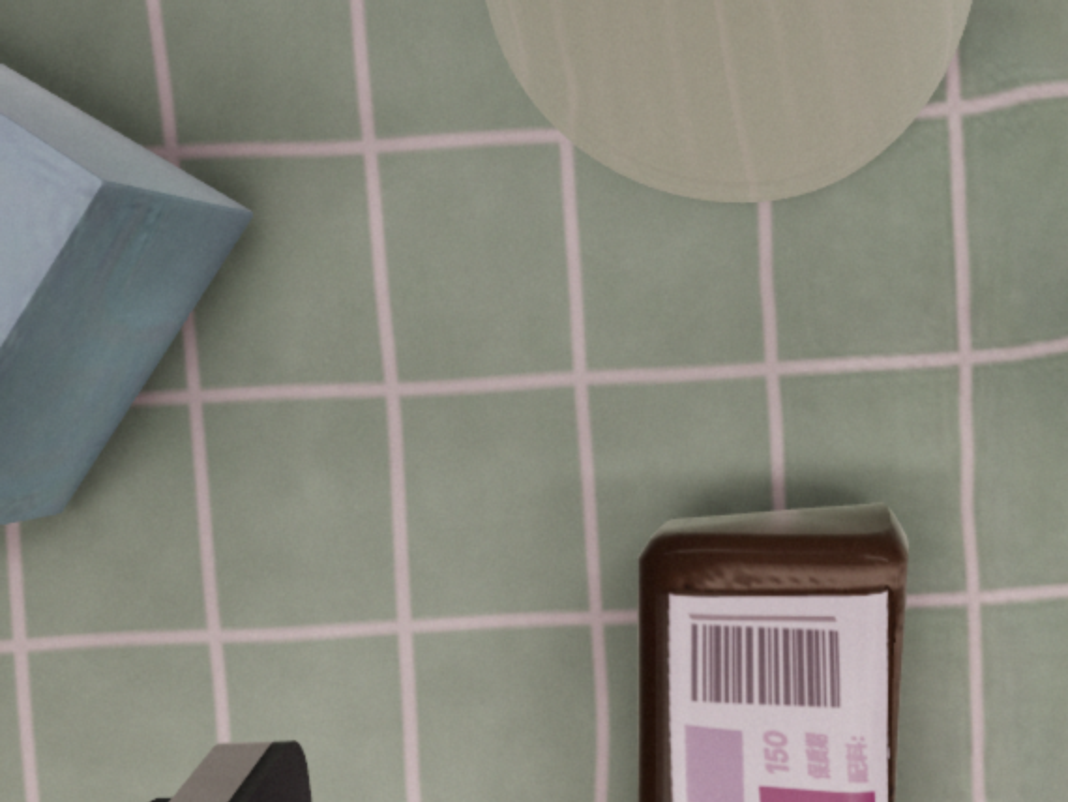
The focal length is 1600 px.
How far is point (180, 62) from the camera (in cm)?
32.3
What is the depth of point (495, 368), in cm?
32.8
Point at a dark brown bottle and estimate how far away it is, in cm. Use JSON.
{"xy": [772, 600], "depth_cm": 28.5}
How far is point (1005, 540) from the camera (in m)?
0.330
